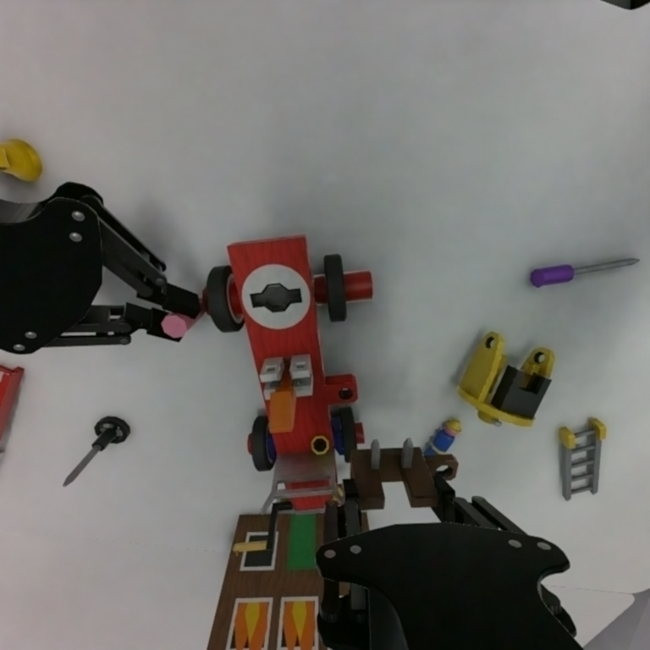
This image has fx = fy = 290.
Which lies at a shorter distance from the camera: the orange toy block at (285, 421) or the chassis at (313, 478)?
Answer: The nearer one is the orange toy block.
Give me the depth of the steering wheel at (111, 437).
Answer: Looks like 27 cm.
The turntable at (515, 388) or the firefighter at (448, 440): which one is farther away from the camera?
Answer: Probably the firefighter.
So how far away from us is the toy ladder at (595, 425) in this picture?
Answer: 29 cm.
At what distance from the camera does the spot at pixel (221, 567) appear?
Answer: That's 39 cm.
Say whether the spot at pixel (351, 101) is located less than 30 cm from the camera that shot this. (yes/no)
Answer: yes
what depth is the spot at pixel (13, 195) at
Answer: Approximately 20 cm.
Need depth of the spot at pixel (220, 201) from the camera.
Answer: The spot at pixel (220, 201) sits about 21 cm away.
